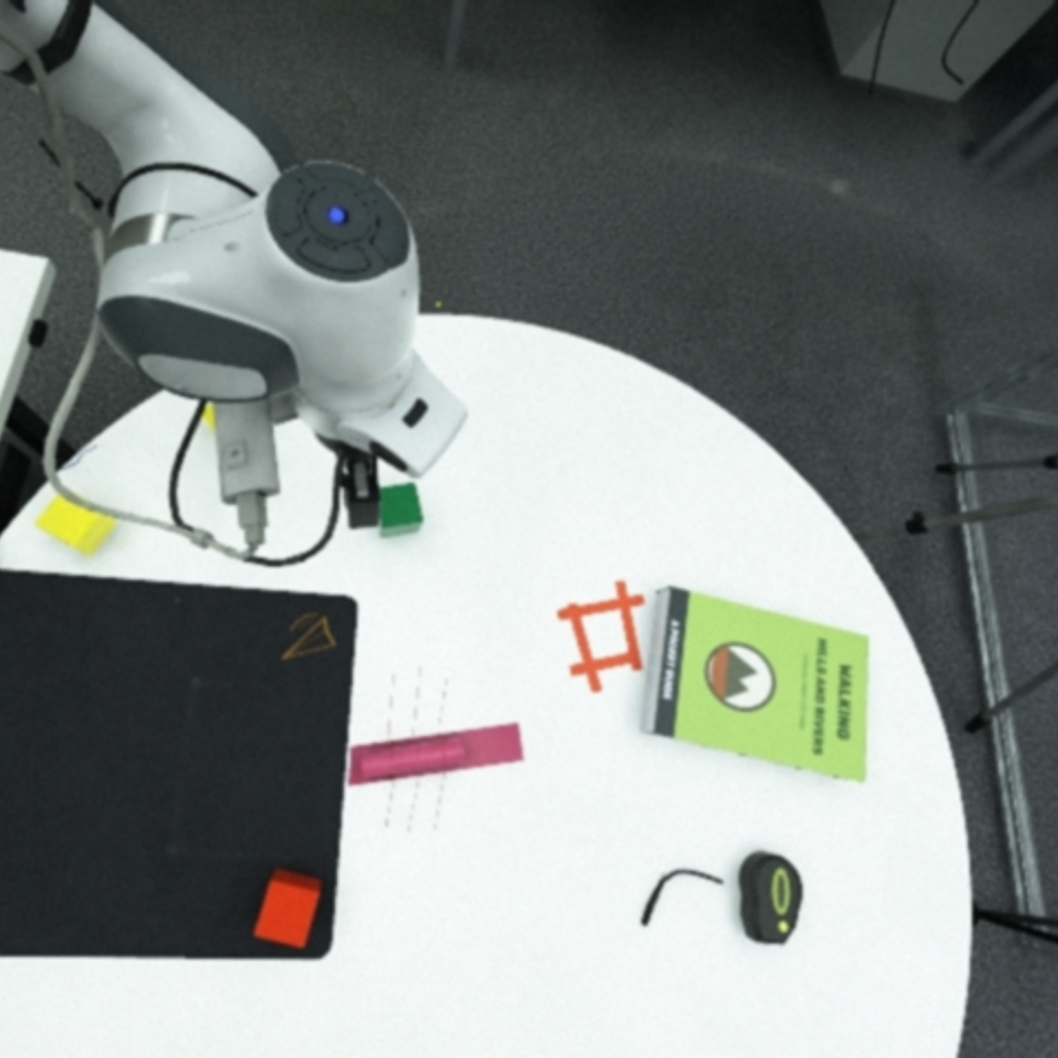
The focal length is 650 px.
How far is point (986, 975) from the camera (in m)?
1.49
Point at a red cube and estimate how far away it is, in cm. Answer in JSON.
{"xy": [287, 893], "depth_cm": 61.9}
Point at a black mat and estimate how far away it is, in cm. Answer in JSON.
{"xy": [188, 706], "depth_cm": 69.9}
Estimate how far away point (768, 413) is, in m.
1.82
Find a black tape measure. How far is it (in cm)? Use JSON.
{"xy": [779, 898], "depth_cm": 69.8}
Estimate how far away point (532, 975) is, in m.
0.68
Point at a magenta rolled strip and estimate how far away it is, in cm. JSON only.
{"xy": [439, 750], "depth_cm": 69.9}
